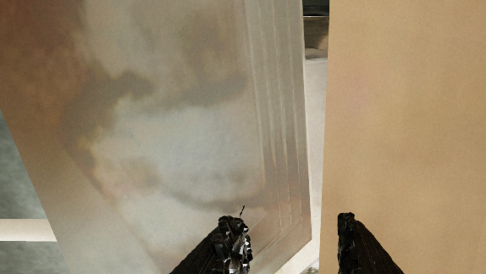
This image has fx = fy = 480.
> Please estimate the fingertips' distance from point column 419, row 182. I need it in cm.
3.3 centimeters
> Is the gripper pointing at point column 61, row 67 tightly enough, meaning within 2.8 centimeters? Write 1 for yes and 0 for no.
0
> From where this photo was taken, how far away is point column 61, row 67, in cm?
12.6 centimeters
> Point column 377, row 5 — left of the gripper or not? Write 1 for yes and 0 for no.
0
> if the hand moves 4 centimeters straight ahead, does it still fall short of point column 377, row 5
Write 1 for yes and 0 for no.
0
